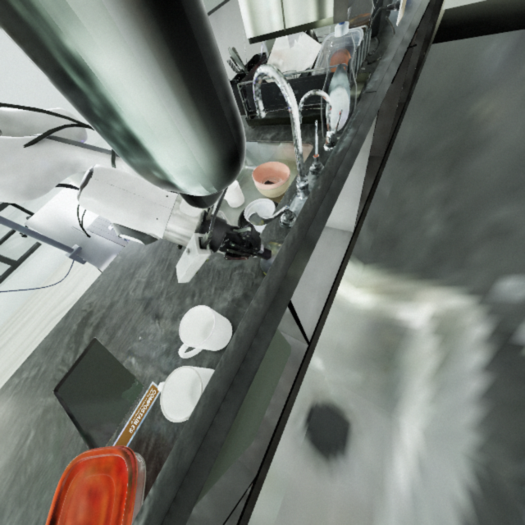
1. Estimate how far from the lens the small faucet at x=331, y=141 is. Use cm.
64.1 cm
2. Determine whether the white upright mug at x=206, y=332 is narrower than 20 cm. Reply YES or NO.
YES
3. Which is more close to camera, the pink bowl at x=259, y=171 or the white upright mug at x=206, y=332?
the white upright mug
